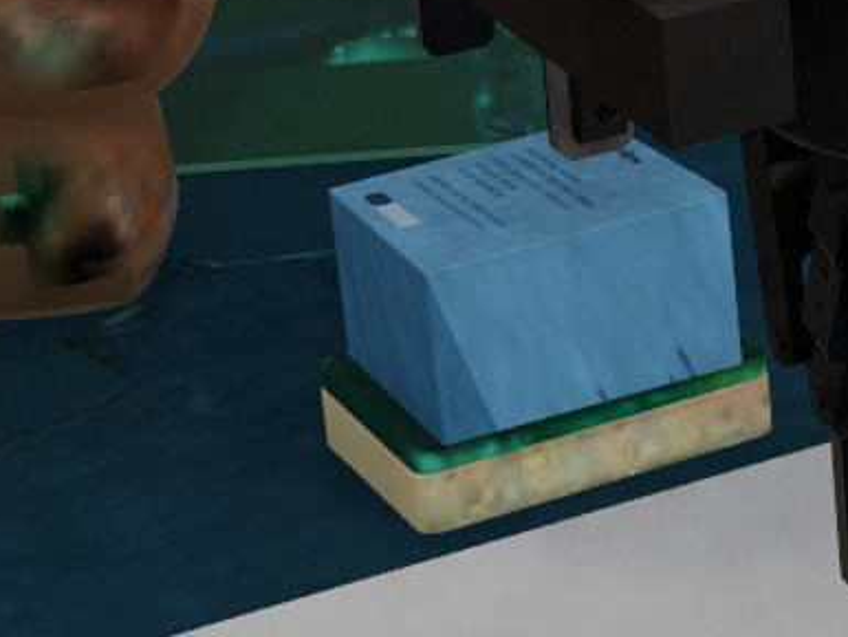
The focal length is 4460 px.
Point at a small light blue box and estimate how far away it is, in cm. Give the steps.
Location: (613, 243)
Edge pixels: (345, 328), (728, 225)
Span in the image = √((728 − 345)² + (328 − 225)²) = 397 px
Actual span ≈ 11.6 cm
Distance from the camera = focal length × actual span / span in the image = 4460 × 11.6 / 397 = 130.3 cm
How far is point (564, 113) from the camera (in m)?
1.192
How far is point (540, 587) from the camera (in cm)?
118.4
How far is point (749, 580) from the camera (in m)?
1.177
